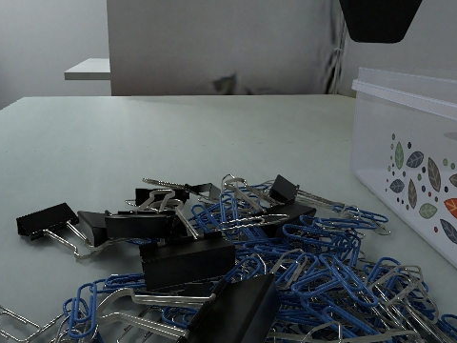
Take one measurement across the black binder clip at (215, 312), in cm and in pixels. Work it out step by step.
Physical size ≈ 5.5 cm
Opposite edges: (98, 324), (280, 306)
Apparent size = sqrt((280 - 98)^2 + (324 - 306)^2) = 183 px
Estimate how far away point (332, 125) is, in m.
0.446
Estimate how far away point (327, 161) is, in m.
0.301
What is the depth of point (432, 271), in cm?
15.3
